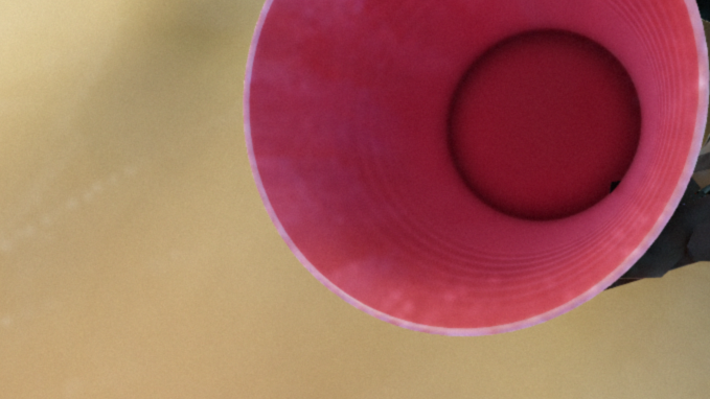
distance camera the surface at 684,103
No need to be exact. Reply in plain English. From the lens, the surface at 684,103 is about 11 cm away.
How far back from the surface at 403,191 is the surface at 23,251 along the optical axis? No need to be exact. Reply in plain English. Behind the surface at 403,191, at a greater camera distance, sits the surface at 23,251, by 20 cm.
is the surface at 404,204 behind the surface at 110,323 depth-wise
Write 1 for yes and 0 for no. 0
